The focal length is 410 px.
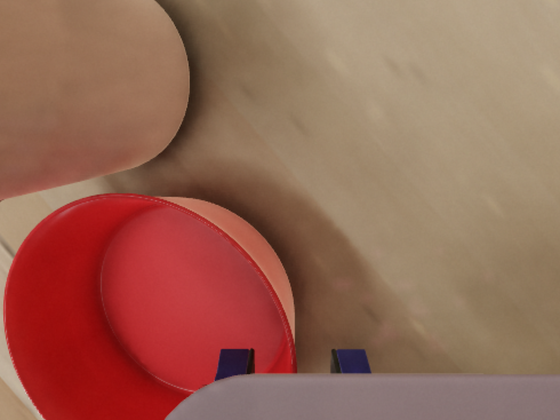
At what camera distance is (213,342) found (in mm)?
194

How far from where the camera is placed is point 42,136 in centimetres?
10.1

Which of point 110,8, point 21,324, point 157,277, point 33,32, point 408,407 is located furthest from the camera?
point 157,277

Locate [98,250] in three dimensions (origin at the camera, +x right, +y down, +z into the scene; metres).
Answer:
(-0.084, 0.019, 0.193)

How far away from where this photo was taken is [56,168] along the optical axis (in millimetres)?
116

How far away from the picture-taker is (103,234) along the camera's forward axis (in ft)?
0.613

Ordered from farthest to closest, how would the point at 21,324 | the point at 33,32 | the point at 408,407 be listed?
1. the point at 21,324
2. the point at 33,32
3. the point at 408,407

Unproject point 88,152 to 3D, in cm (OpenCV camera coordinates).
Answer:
(-5.7, -1.7, 12.3)

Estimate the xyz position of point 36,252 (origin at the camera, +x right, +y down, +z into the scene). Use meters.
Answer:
(-0.094, 0.016, 0.160)

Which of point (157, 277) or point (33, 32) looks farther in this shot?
point (157, 277)

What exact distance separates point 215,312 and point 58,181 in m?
0.093

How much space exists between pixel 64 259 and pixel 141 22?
0.103 metres

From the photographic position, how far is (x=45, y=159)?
0.352 ft

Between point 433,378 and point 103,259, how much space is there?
0.577 ft

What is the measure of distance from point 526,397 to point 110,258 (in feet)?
0.595

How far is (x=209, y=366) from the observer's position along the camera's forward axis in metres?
0.197

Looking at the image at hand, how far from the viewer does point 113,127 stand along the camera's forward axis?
4.96 inches

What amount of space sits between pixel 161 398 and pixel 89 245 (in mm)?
81

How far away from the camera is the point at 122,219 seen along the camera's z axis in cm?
18.7

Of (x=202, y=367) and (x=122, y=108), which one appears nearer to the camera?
(x=122, y=108)

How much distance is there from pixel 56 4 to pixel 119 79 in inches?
1.03

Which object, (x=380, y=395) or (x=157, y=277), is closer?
(x=380, y=395)

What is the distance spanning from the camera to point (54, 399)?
0.572 feet
